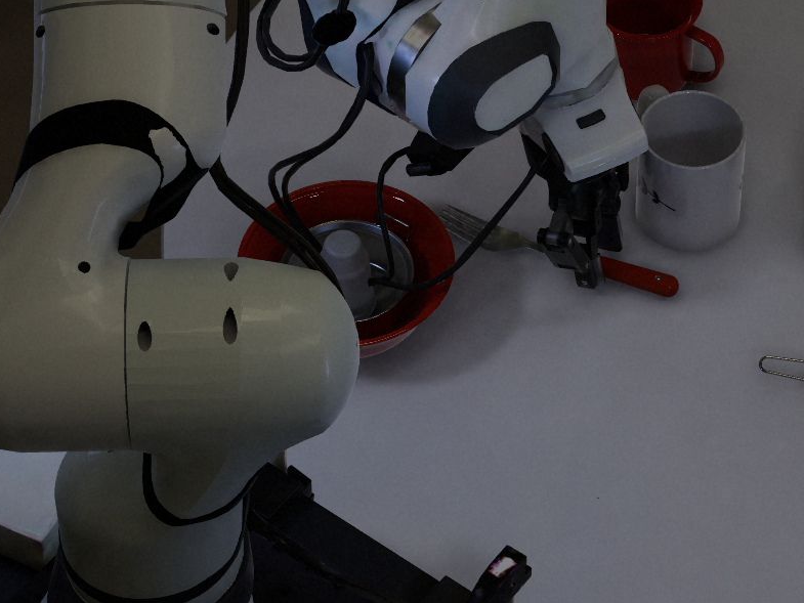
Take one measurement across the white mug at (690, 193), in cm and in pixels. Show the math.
Physical span ≈ 12.5 cm
Edge pixels: (690, 251), (692, 90)
Apparent span = sqrt((692 - 690)^2 + (251 - 90)^2) = 161 px
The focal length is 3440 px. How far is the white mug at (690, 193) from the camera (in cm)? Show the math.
Depth = focal length * physical span / apparent span = 3440 * 12.5 / 161 = 267.1 cm
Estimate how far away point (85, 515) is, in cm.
202.0
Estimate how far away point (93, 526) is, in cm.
201.7
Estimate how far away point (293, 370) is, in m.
1.916
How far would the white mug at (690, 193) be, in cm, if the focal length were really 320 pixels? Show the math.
Depth = focal length * physical span / apparent span = 320 * 12.5 / 161 = 24.8 cm
